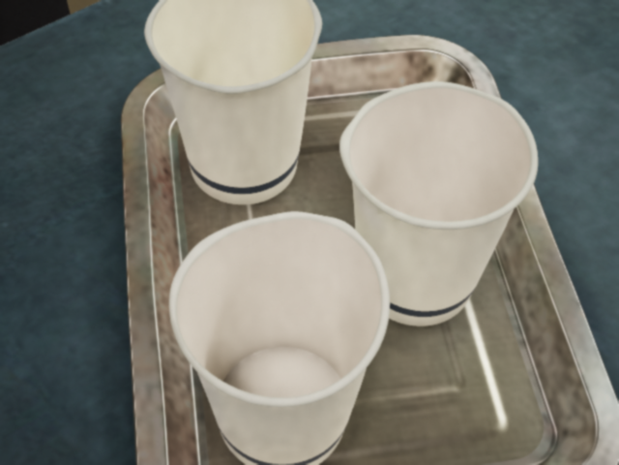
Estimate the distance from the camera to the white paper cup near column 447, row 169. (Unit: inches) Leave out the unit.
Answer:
15.6
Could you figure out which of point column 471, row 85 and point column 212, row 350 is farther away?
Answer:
point column 471, row 85
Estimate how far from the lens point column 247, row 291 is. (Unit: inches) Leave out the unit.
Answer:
13.7
